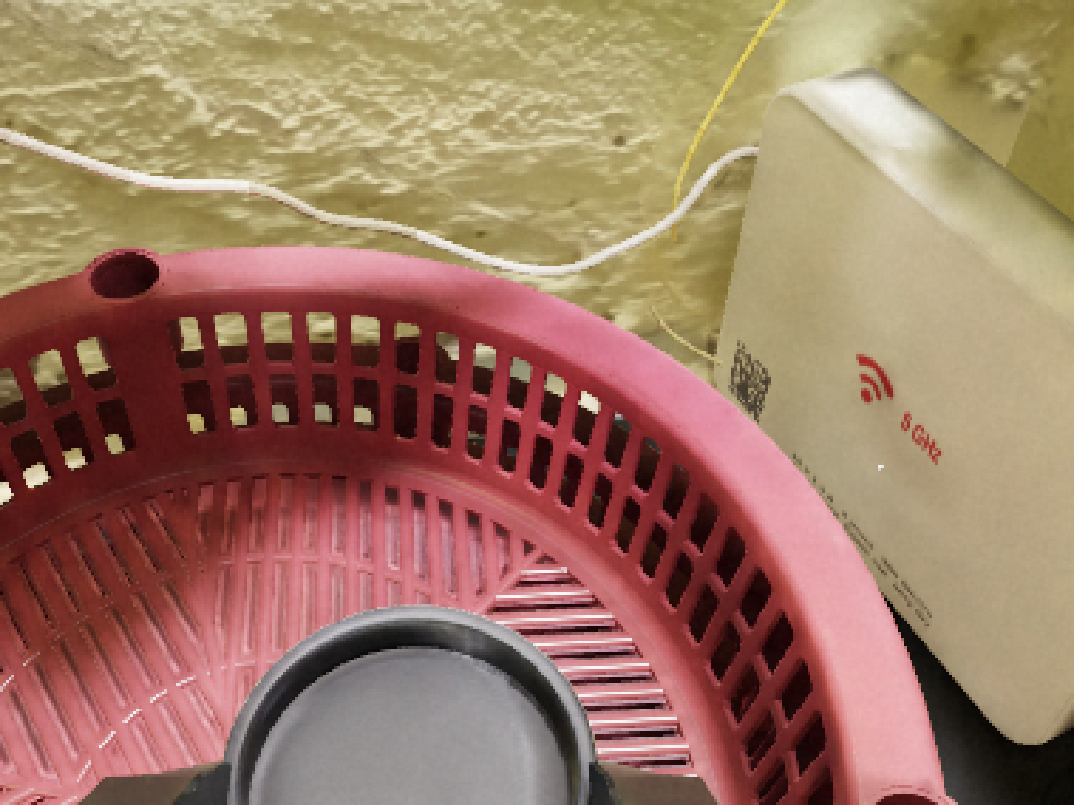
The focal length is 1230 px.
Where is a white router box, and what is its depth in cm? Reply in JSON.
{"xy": [1047, 454], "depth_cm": 38.2}
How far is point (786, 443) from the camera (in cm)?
52.2
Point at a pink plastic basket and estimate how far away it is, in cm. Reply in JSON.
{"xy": [168, 670], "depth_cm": 34.0}
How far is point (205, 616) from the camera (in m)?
0.352
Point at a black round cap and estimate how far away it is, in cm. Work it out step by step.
Pixel: (480, 769)
Opposite edges: (230, 776), (589, 776)
Span in the image = 589 - 230 = 359 px
Actual span ≈ 5.3 cm
Distance from the camera = focal length * actual span / span in the image = 1230 * 5.3 / 359 = 18.2 cm
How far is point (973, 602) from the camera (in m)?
0.438
